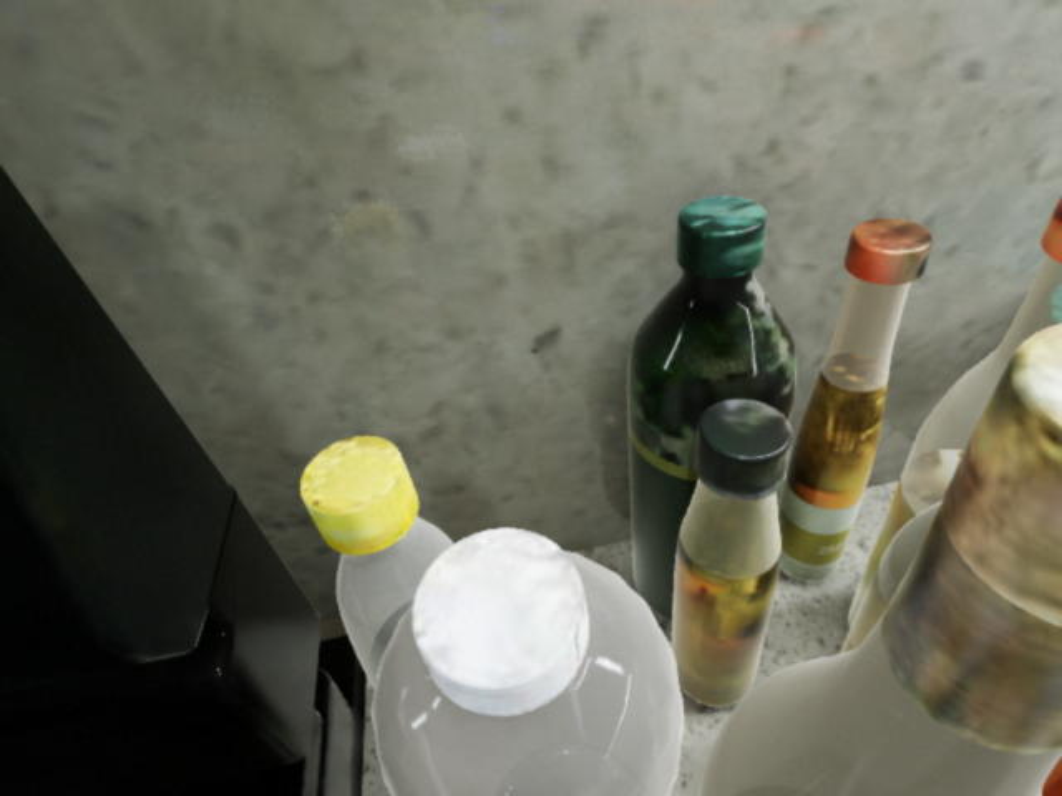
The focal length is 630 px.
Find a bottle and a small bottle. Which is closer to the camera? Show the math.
Bottle: at (807, 534), depth ≈ 33.3 cm
Small bottle: at (740, 541), depth ≈ 23.2 cm
Comparison: 23.2 < 33.3
Closer: small bottle
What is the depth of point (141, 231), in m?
0.227
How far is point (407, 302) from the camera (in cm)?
26.4
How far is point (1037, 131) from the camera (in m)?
0.261
